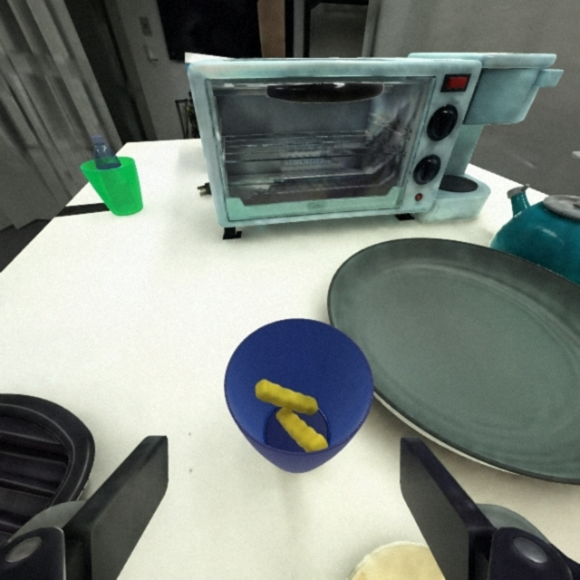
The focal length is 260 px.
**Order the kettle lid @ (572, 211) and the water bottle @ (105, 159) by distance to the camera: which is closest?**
The kettle lid.

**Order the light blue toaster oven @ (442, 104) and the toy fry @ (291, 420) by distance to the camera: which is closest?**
The toy fry.

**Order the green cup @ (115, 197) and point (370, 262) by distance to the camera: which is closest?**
Point (370, 262).

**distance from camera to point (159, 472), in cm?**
9.1 centimeters.

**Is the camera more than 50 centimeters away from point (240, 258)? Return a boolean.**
False

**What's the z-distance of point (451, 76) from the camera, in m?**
0.294 meters.

